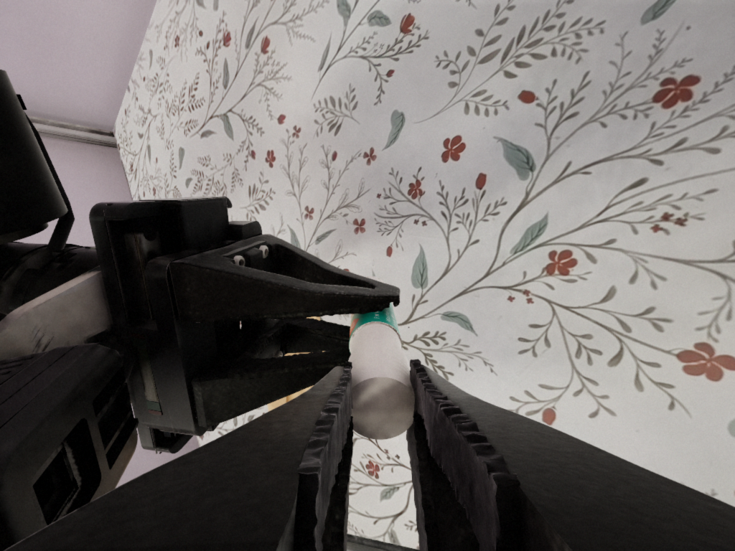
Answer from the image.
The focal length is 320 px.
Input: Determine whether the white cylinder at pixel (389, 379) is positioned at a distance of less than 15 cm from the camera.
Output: yes
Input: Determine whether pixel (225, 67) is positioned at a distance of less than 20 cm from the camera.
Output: no
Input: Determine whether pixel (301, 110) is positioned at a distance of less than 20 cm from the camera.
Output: no
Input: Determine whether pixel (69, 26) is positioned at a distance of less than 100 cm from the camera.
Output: yes
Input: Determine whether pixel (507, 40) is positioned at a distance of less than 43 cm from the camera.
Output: yes
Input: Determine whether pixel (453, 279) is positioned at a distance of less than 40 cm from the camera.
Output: yes
